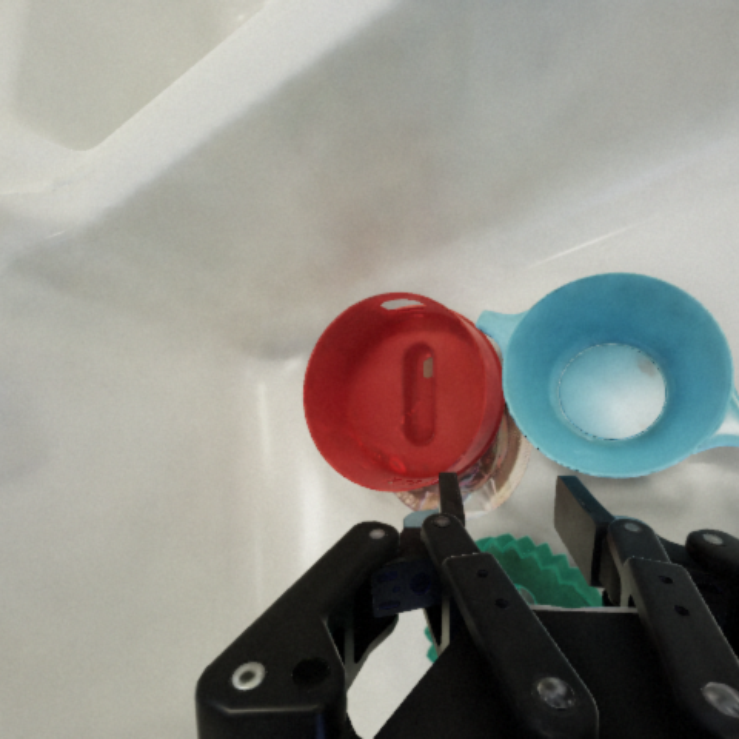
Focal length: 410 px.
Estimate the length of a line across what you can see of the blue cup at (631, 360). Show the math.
Actual size: about 9.5 cm
Edge pixels: (620, 272), (646, 475)
Size in the image = sqrt((646 - 620)^2 + (475 - 272)^2) = 205 px
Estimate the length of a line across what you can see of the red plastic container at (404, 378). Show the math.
Actual size: about 12.1 cm
Edge pixels: (404, 292), (404, 491)
Size in the image = 491 - 292 = 199 px
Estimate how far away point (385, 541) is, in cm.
10.8
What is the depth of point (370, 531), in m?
0.11
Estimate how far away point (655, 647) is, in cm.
7.3
